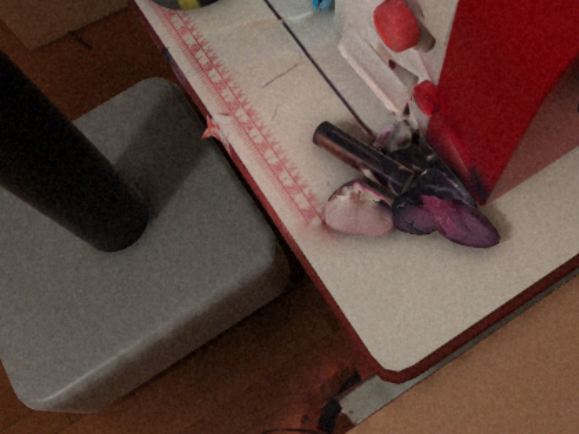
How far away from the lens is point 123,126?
1.17m

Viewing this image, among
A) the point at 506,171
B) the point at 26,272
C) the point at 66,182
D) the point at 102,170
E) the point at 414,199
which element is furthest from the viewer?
the point at 26,272

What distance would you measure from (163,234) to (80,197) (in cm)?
22.3

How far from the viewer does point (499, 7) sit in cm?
32.5

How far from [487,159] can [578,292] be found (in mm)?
171

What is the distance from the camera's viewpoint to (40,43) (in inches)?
62.43

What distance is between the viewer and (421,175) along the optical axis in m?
0.49

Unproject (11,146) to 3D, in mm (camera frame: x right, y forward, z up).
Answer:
(-328, 717, 83)

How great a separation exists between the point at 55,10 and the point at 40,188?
2.920ft

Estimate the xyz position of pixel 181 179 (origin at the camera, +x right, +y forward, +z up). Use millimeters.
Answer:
(-199, 1111, 68)

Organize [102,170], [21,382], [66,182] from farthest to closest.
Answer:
[21,382] → [102,170] → [66,182]

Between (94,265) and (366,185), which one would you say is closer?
(366,185)

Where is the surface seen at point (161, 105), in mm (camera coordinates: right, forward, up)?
(-247, 1170, 216)

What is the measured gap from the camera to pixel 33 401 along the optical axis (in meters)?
1.01

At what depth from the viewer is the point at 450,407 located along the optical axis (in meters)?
0.49

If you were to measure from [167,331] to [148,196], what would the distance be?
0.828 feet

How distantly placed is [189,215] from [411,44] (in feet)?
2.40

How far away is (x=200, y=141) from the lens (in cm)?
113.3

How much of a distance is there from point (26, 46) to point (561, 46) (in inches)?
61.18

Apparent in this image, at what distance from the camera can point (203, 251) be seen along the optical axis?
105.8 cm

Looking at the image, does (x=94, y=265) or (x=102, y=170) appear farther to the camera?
(x=94, y=265)

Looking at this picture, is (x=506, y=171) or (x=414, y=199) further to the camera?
(x=414, y=199)

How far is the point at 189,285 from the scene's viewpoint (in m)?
1.04
